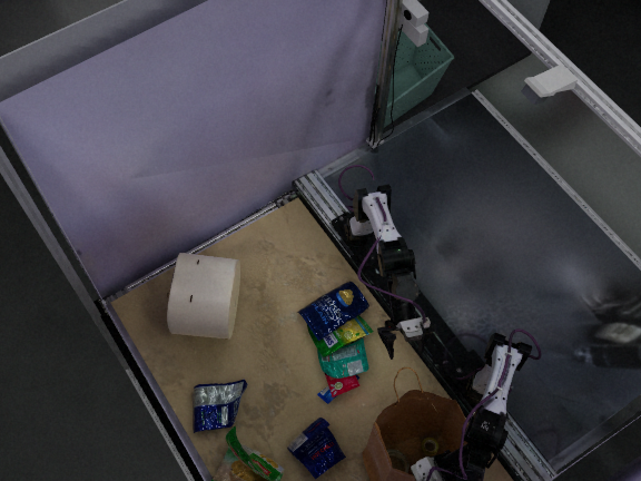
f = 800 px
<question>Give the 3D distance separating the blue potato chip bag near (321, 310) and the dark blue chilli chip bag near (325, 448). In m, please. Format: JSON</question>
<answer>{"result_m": 0.41}</answer>
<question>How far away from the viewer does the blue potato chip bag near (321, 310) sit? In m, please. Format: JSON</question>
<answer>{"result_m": 2.42}</answer>
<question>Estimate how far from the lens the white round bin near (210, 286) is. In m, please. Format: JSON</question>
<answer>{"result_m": 2.23}</answer>
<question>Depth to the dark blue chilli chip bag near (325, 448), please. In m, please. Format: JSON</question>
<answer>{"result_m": 2.24}</answer>
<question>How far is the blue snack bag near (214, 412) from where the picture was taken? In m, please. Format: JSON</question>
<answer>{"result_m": 2.29}</answer>
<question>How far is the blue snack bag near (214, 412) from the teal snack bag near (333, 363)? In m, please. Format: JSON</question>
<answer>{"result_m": 0.38}</answer>
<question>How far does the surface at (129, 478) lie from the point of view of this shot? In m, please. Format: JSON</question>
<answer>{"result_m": 2.96}</answer>
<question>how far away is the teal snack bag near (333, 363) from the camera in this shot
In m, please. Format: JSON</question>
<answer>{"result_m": 2.37}</answer>
